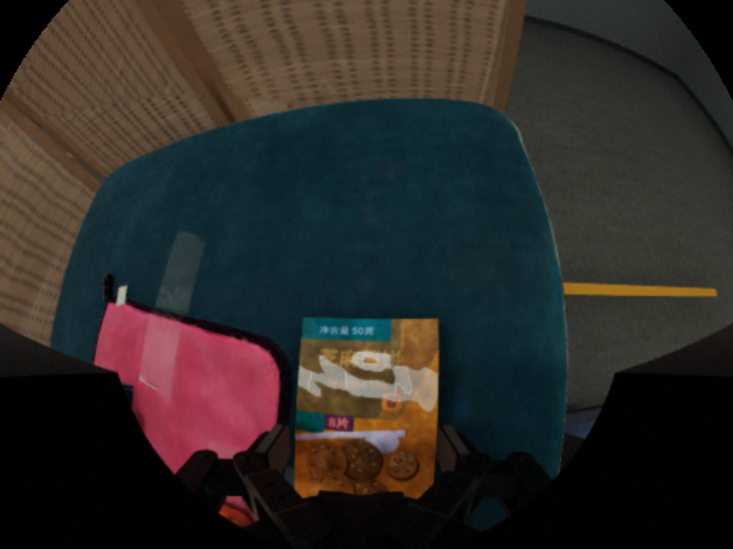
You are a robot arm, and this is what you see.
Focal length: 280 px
Pick the farther one: the spot at pixel column 329, row 43 or the spot at pixel column 437, row 466.
The farther one is the spot at pixel column 329, row 43.
From the camera, how far is the spot at pixel column 305, row 393?
Maybe 15.7 cm.
Tell me the distance from the camera to the spot at pixel column 397, row 376.
Estimated at 15.3 cm.
